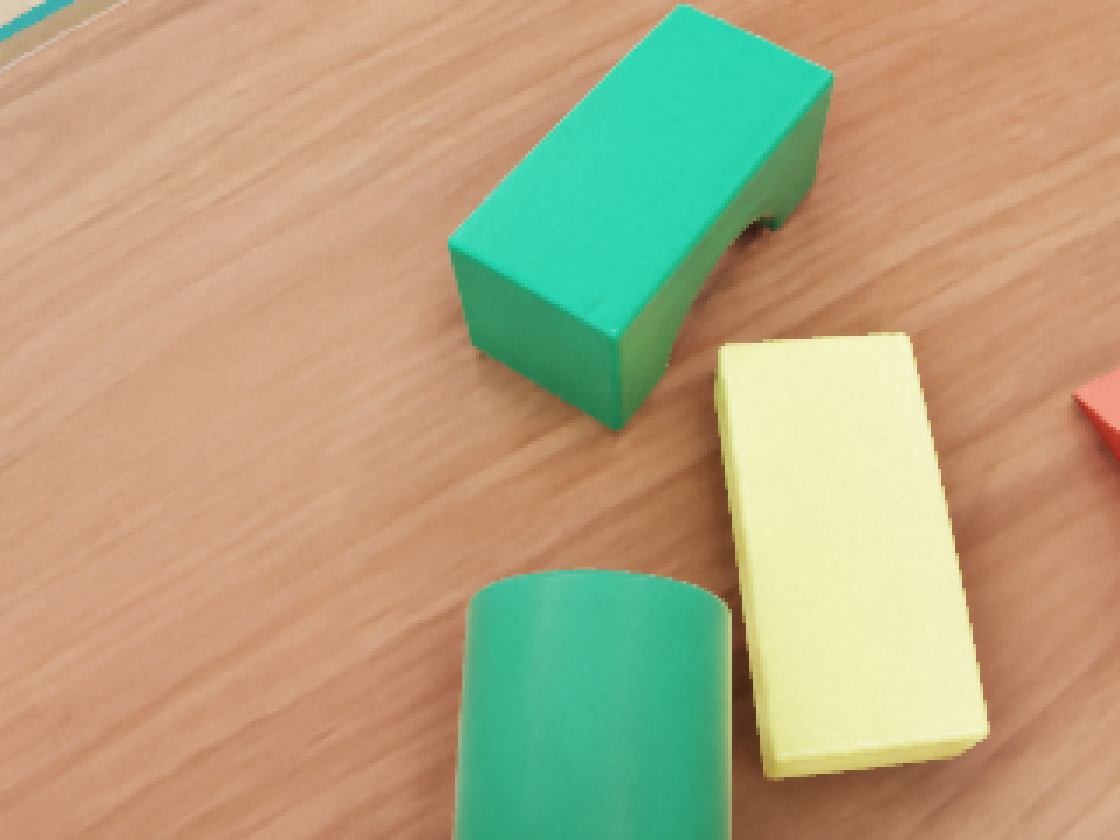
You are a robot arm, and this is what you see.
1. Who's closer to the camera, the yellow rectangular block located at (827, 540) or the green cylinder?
the green cylinder
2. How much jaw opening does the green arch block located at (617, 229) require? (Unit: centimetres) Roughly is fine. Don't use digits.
three centimetres
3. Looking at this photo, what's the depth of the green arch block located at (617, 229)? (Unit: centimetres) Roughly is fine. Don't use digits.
fifteen centimetres
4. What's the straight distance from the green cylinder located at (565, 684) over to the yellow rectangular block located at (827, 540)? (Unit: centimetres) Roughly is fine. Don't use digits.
five centimetres
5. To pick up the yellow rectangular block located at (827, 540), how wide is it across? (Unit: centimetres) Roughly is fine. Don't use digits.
three centimetres
